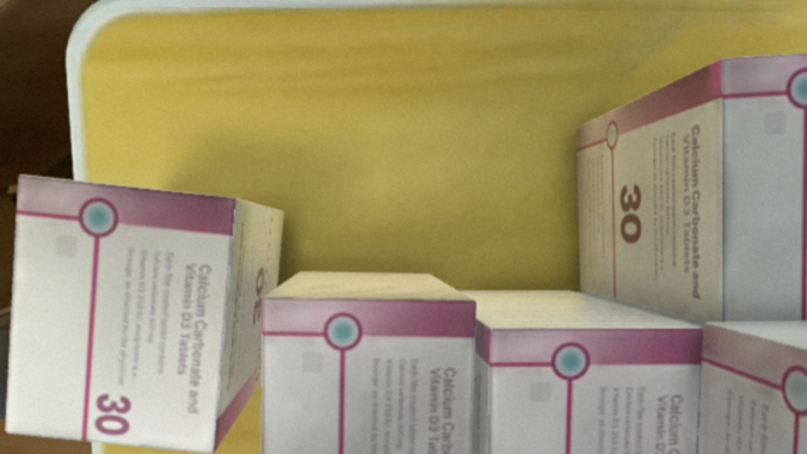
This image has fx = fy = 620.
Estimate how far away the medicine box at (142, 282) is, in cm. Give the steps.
Real size ≈ 6.1 cm
Edge pixels: (125, 445), (152, 188)
Size in pixels = √((152 − 125)² + (445 − 188)²) = 258 px
Depth = focal length × real size / size in pixels = 620 × 6.1 / 258 = 14.7 cm
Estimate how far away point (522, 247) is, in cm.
23.8
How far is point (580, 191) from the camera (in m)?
0.233
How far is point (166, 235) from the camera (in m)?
0.144
